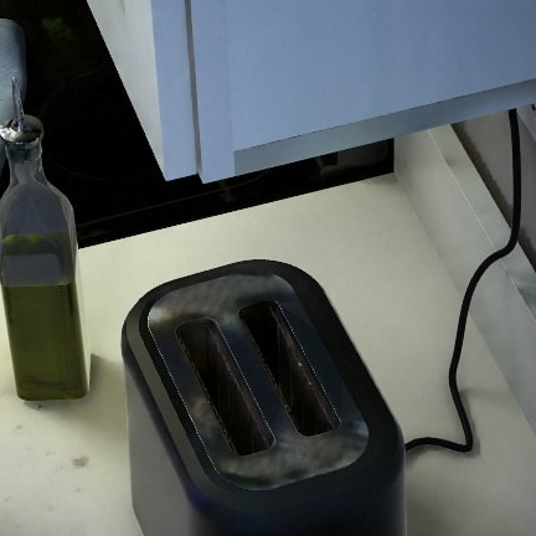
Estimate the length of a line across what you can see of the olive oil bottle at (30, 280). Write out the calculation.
Actual size ≈ 6.4 cm
Edge pixels: (0, 284), (80, 275)
Size in the image = sqrt((80 - 0)^2 + (284 - 275)^2) = 81 px
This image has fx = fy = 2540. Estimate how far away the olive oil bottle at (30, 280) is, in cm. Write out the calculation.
Distance from the camera = focal length * actual size / size in the image = 2540 * 6.4 / 81 = 200.7 cm
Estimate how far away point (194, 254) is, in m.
2.081
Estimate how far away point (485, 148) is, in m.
1.977
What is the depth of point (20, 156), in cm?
181.8
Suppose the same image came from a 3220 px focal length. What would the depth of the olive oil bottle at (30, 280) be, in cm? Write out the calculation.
Distance from the camera = focal length * actual size / size in the image = 3220 * 6.4 / 81 = 254.4 cm
